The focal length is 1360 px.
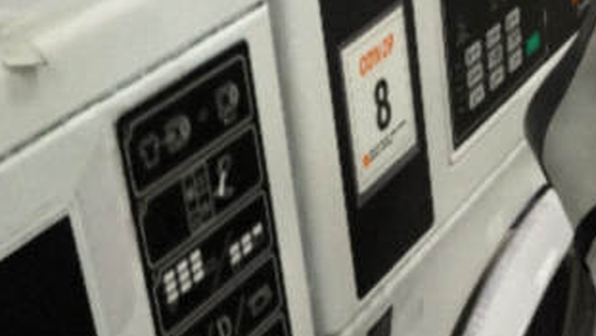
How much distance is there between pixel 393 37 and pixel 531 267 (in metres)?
0.29

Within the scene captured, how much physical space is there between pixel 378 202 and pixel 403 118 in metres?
0.06

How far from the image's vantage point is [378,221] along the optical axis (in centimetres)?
82.3

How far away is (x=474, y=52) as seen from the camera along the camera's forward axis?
0.92m

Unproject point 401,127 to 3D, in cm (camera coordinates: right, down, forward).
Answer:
(6.3, -2.5, 83.5)

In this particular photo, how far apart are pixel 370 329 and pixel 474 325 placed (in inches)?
7.06

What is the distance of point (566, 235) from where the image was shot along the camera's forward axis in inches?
41.58

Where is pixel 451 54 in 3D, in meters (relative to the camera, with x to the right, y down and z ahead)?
(0.100, -0.073, 0.887)

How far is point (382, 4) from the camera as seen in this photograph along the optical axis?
79.7cm

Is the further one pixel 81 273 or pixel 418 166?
pixel 418 166

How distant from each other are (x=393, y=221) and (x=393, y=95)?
0.08 meters

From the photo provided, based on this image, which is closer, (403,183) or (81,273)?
(81,273)

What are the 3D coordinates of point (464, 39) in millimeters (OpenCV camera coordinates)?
(110, -85, 903)

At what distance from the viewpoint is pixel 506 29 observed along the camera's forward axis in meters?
0.96

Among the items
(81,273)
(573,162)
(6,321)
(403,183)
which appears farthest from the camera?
(403,183)

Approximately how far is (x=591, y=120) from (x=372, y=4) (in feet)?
0.58

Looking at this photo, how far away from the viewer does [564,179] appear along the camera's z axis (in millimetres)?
675

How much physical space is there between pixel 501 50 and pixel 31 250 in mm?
487

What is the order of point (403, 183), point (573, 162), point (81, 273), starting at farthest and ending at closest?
point (403, 183)
point (573, 162)
point (81, 273)

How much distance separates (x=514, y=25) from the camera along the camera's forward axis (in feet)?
3.20

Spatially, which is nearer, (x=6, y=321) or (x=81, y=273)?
(x=6, y=321)

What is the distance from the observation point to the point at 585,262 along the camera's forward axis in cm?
67.2

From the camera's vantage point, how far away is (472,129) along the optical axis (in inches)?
36.60
